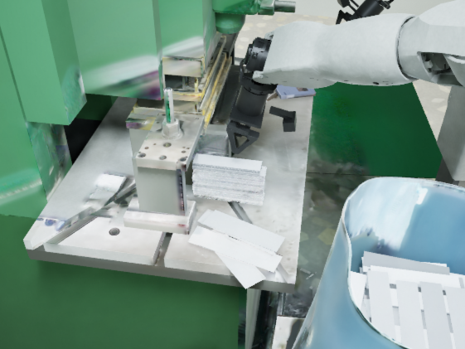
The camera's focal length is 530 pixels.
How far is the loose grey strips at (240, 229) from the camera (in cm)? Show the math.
Actual span ≈ 17.6 cm
Edges: (208, 216), (280, 245)
Span in pixels = sqrt((280 - 208)^2 + (245 - 216)^2) = 78 px
Depth = focal length * actual span / span in pixels = 530 * 17.6 / 78 = 119.6 cm
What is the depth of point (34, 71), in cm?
101.7
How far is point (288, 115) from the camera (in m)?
1.078
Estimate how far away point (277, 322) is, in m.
1.156
